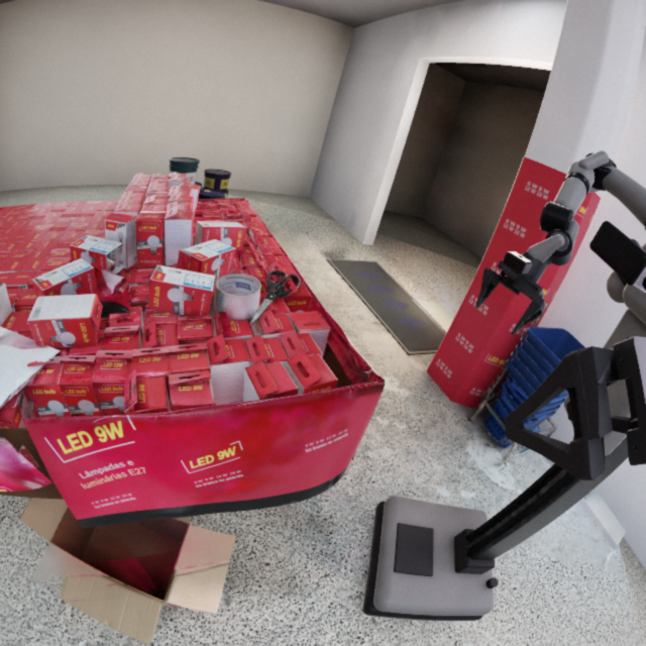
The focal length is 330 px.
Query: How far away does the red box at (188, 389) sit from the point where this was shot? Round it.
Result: Estimated at 16in.
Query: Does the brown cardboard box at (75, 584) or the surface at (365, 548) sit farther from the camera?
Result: I'd go with the surface at (365, 548).
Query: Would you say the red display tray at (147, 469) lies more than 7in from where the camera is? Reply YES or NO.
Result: YES.
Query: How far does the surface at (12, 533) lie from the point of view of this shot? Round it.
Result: Estimated at 27in.
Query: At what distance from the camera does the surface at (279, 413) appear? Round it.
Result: Approximately 17in.
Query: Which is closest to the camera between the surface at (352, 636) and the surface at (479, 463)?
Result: That would be the surface at (352, 636).
